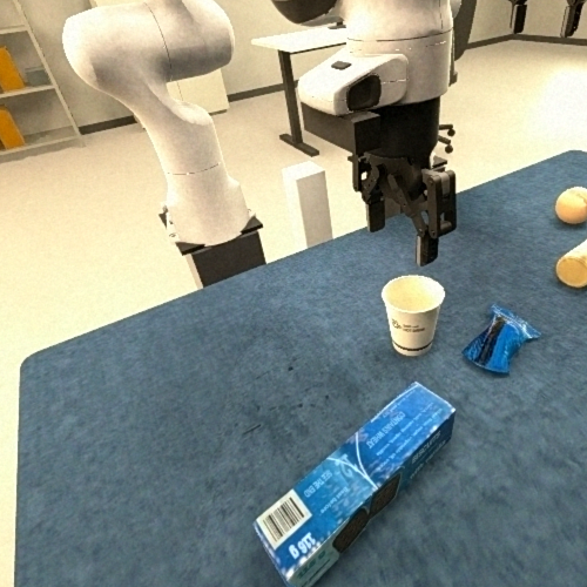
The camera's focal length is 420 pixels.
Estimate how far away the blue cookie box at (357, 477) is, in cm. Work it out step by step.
Real span ≈ 21.3 cm
Endpoints: (273, 562), (439, 396)
Span in pixels = √((439 − 273)² + (562 − 396)²) = 235 px
Depth = focal length × real span ÷ span in pixels = 420 × 21.3 ÷ 235 = 38.1 cm
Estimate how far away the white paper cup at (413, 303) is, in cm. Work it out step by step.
Real span ≈ 10.4 cm
Endpoints: (413, 275), (413, 355)
Span in pixels = 355 − 275 = 80 px
Depth = focal length × real span ÷ span in pixels = 420 × 10.4 ÷ 80 = 54.6 cm
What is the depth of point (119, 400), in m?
0.537
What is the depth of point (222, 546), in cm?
39.0
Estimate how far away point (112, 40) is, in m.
0.599
